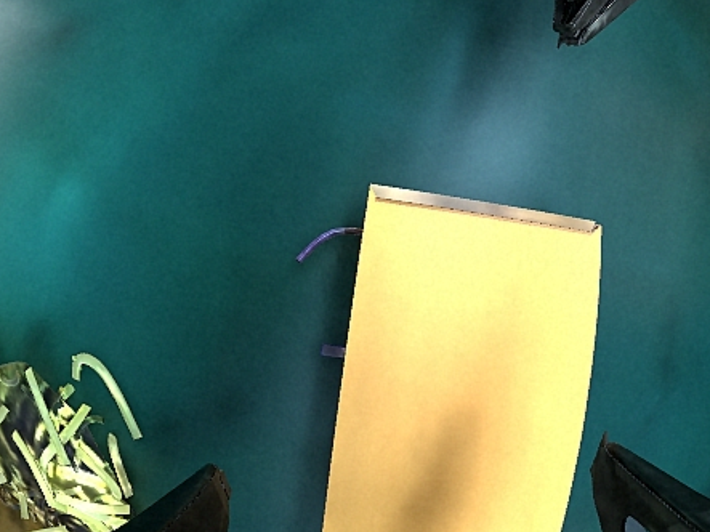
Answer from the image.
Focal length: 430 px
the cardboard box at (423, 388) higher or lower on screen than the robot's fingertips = higher
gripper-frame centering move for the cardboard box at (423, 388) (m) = right 0.008, down 0.029
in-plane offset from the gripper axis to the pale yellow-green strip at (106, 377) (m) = left 0.175, down 0.063
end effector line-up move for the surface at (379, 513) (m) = left 0.010, down 0.077
